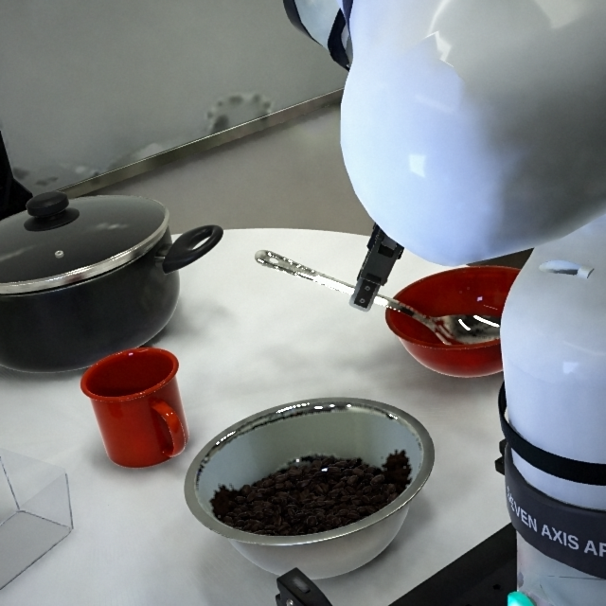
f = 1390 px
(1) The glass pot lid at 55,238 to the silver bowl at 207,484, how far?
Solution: 0.43 m.
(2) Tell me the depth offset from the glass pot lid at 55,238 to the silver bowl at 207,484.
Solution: -0.33 m.
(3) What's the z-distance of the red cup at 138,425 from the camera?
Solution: 1.26 m.
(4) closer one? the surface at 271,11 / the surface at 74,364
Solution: The surface at 74,364.
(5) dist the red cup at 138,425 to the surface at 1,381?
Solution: 0.29 m.
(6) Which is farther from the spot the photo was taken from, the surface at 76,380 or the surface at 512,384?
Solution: The surface at 76,380.
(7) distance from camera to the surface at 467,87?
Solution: 0.51 m.
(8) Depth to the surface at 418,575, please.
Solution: 1.08 m.
